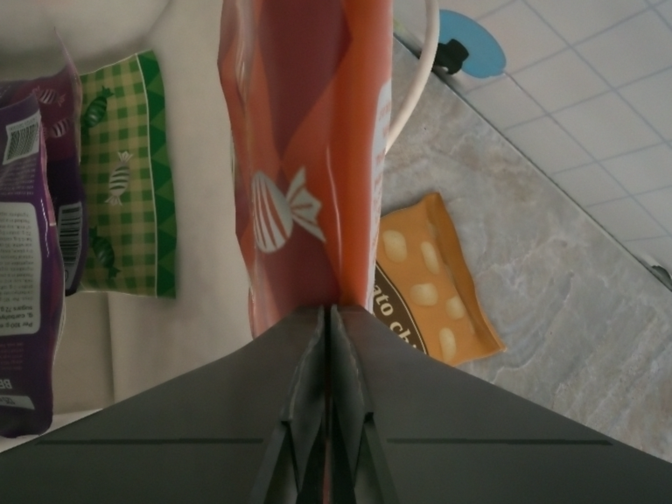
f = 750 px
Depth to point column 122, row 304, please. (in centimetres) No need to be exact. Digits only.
48
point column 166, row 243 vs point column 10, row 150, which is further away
point column 166, row 243
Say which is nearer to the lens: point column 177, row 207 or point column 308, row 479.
point column 308, row 479
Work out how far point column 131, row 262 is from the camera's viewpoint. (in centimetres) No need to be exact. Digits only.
41
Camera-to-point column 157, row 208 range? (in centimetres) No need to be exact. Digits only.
41
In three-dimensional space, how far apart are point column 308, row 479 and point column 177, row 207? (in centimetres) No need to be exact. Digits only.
33
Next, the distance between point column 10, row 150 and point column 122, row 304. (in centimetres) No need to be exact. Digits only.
16
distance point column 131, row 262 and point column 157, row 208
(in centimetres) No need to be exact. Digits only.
3
